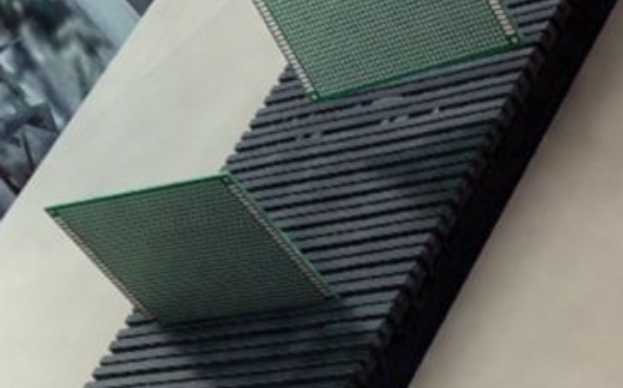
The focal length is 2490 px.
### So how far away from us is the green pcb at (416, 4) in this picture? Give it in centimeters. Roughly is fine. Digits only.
107

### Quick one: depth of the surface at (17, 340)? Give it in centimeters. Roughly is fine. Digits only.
125

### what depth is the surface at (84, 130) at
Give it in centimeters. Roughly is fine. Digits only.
139

